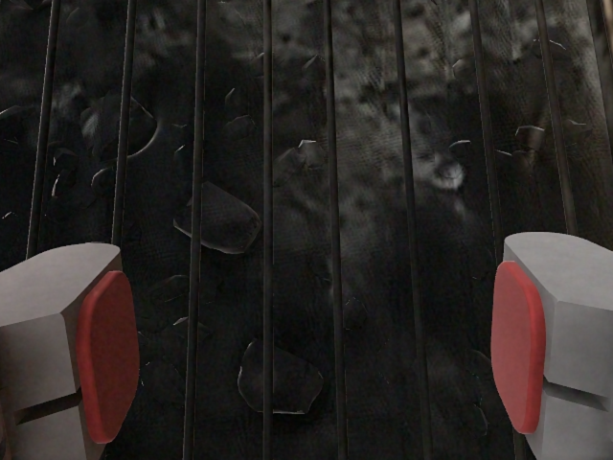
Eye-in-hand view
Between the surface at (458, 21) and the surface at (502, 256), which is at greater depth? surface at (458, 21)
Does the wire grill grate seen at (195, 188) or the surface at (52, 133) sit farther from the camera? surface at (52, 133)
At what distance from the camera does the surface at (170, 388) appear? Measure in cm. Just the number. 20.5
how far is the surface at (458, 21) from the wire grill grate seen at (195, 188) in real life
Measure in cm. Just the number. 14.9
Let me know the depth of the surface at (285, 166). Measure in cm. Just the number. 22.9
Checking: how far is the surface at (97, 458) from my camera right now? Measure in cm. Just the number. 11.0
